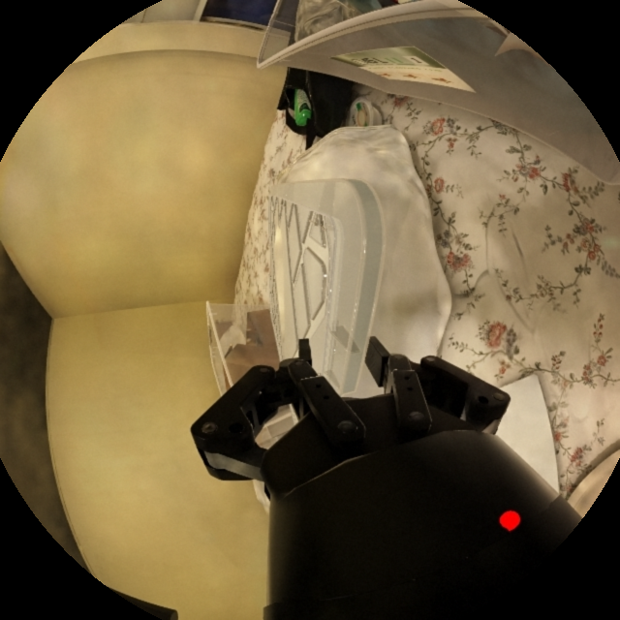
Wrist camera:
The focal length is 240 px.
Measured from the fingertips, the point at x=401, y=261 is 6.4in away.
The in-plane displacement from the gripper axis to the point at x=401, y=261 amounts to 3.8in to the right and 2.5in up.
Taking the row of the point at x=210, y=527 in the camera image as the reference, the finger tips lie above it.
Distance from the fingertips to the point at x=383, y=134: 12.3in.
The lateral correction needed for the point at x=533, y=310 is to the right.
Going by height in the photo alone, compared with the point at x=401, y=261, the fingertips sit lower.
